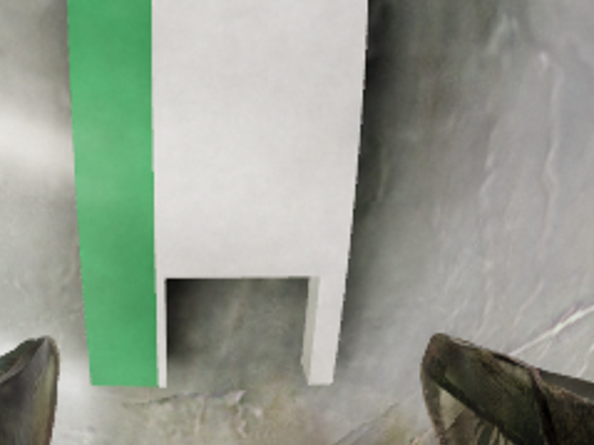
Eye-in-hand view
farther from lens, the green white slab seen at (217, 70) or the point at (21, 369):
the green white slab seen at (217, 70)
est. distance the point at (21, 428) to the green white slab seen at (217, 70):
9 cm
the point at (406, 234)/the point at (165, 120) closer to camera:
the point at (165, 120)
